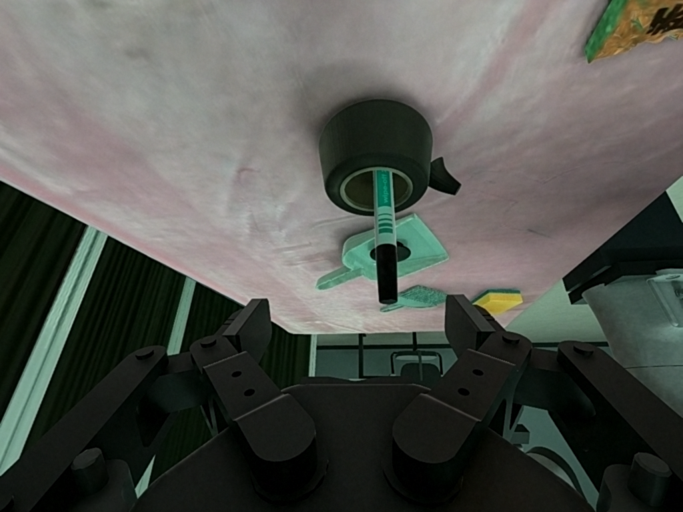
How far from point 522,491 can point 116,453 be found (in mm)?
89

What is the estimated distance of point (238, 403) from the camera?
0.07m

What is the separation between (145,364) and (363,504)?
0.252 ft

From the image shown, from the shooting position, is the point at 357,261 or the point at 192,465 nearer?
the point at 192,465

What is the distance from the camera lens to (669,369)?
0.46m

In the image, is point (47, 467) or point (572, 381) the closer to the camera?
point (47, 467)

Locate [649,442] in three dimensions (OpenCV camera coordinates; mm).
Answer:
(61, 37, 61)

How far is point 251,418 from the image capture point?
0.06 meters

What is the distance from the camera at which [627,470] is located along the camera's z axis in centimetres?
6.3

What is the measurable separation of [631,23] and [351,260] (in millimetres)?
358

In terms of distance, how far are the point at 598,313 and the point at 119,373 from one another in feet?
2.35

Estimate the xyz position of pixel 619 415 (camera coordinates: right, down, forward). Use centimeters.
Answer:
(6.2, 3.5, 6.8)

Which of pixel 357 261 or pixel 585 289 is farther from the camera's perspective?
pixel 585 289

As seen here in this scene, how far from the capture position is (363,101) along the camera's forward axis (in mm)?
229

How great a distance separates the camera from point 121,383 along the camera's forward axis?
86 mm

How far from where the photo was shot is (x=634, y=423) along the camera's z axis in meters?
0.07

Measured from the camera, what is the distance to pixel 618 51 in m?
0.19
